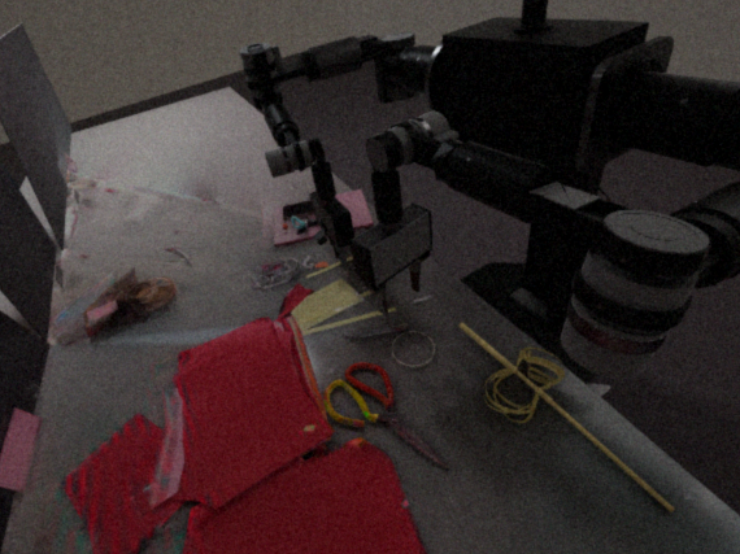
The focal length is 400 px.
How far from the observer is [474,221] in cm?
235.4

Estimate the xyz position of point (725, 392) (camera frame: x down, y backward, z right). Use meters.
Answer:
(0.372, -1.469, 1.172)

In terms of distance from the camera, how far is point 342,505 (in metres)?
0.61

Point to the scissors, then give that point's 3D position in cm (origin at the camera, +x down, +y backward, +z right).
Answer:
(417, 441), at (25.6, -66.5, 7.1)

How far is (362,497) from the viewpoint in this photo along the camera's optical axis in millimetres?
617

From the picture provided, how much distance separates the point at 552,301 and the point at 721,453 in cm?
131.9

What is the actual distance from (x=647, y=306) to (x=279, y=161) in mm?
647

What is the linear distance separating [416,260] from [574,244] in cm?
32.1

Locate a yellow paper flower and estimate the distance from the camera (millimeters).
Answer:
(566, 415), 660 millimeters

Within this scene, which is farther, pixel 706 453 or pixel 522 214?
pixel 706 453

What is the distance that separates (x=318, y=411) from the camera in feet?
2.34

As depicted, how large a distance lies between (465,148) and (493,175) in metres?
0.06

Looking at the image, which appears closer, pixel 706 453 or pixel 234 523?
pixel 234 523

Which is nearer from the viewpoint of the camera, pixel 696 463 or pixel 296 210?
pixel 296 210

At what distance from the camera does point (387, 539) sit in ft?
1.89

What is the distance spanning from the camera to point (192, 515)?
2.034 feet

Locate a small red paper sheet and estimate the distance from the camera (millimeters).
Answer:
(111, 517), 634 millimeters

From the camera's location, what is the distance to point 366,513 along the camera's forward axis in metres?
0.60

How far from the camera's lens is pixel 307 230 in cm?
114.6

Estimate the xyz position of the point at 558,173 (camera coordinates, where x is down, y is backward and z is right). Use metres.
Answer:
(-0.203, -0.779, 0.357)
